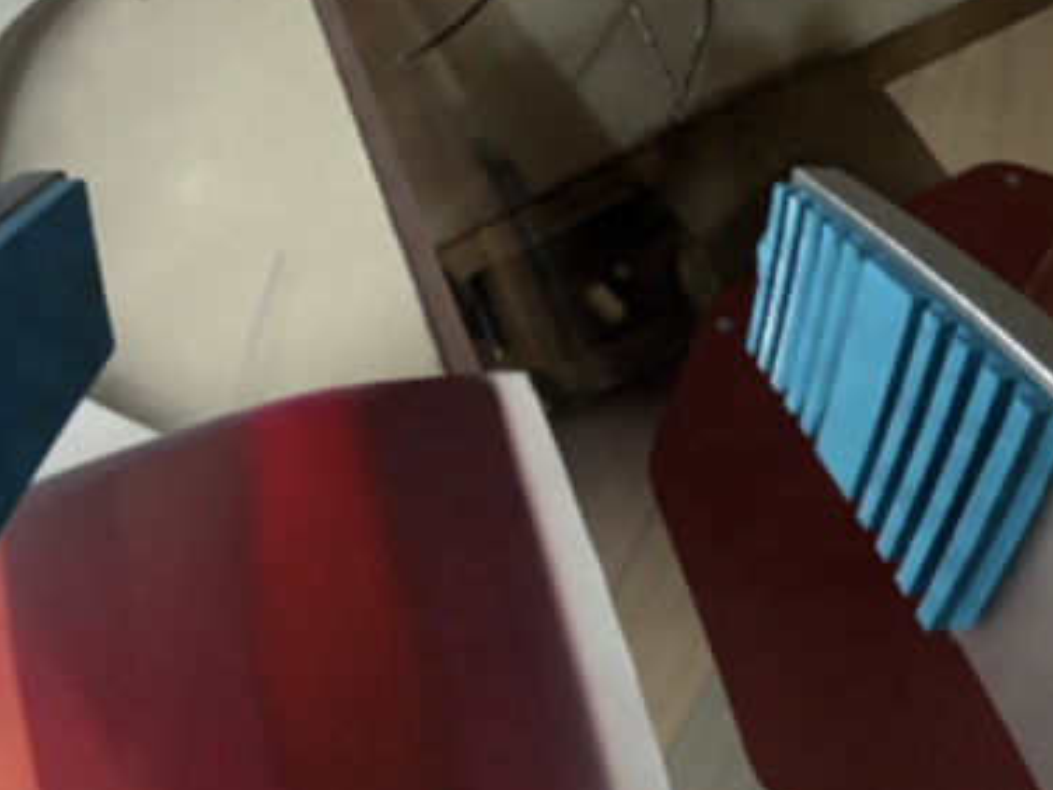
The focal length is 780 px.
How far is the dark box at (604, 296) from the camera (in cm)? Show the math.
Real span: about 26.5 cm
Edges: (495, 353), (700, 248)
Span in the image = sqrt((700 - 495)^2 + (353 - 248)^2) = 230 px
Distance from the camera = focal length * real span / span in the image = 780 * 26.5 / 230 = 89.9 cm
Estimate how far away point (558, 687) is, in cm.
8.9
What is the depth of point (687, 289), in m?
0.84
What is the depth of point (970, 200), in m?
0.58
